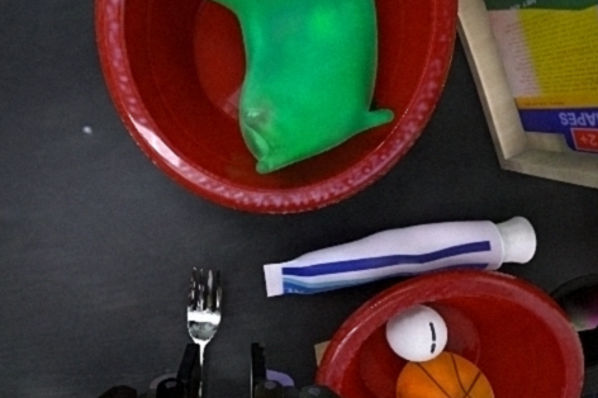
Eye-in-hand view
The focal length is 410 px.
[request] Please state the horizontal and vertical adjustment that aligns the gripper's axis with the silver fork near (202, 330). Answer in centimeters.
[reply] left: 2.2 centimeters, then down: 2.1 centimeters
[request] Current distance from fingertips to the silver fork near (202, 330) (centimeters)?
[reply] approx. 8.9 centimeters
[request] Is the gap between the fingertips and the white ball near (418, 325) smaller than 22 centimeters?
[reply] yes
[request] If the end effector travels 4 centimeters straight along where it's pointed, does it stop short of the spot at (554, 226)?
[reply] yes
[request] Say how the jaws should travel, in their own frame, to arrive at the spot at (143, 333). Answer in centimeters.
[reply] left: 6.7 centimeters, then down: 2.7 centimeters, then forward: 8.9 centimeters
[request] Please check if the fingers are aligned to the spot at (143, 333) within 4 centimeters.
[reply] no
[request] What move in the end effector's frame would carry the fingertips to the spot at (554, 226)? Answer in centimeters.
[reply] right: 22.8 centimeters, then up: 5.7 centimeters, then forward: 8.6 centimeters
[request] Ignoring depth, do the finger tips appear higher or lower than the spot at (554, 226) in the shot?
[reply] lower
